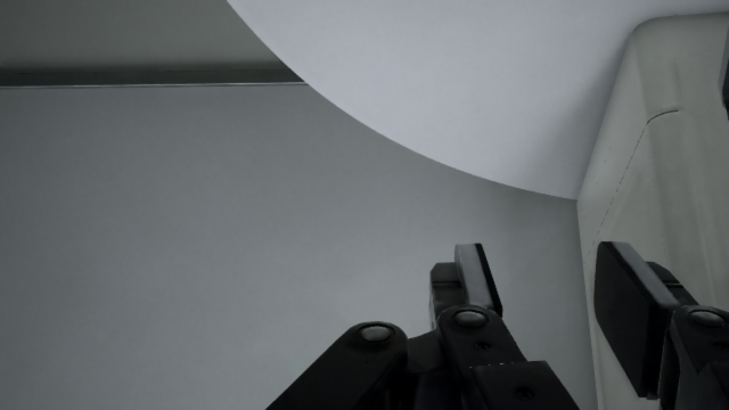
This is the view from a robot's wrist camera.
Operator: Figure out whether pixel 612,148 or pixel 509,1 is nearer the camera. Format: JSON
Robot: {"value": "pixel 509,1"}
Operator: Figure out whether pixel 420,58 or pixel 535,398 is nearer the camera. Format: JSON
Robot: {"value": "pixel 535,398"}
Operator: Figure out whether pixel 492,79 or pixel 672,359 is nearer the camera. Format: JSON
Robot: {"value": "pixel 672,359"}
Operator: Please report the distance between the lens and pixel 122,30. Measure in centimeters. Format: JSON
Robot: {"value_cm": 82.9}
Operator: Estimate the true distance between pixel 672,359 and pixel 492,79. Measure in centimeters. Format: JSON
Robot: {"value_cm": 35.6}
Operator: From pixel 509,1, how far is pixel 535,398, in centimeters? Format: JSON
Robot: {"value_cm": 33.2}
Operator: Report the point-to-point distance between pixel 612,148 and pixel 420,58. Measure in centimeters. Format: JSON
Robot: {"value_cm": 16.0}
